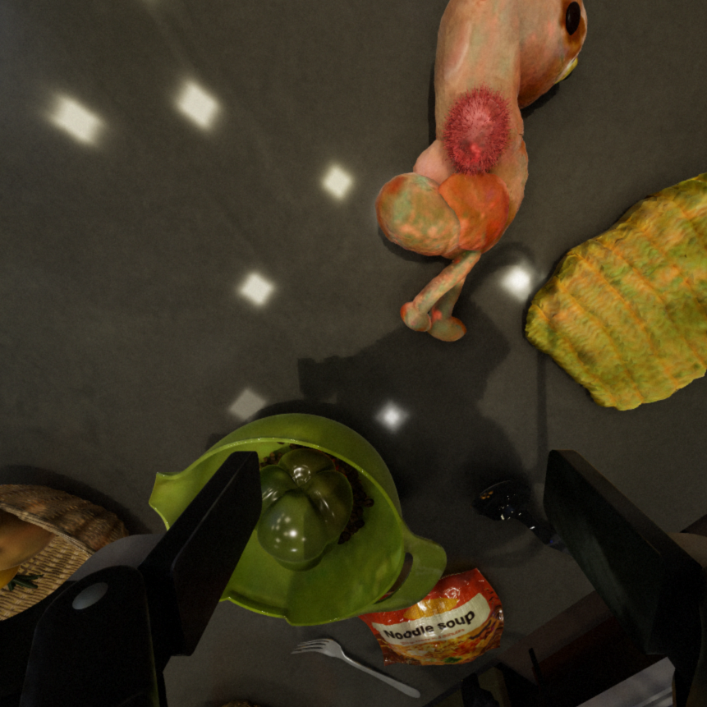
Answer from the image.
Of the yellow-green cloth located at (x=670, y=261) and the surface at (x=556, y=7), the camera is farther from the yellow-green cloth located at (x=670, y=261).
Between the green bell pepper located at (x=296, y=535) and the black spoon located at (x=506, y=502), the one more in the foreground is the green bell pepper.
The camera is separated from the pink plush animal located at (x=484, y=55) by 16 centimetres.
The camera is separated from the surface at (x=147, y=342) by 32 centimetres.
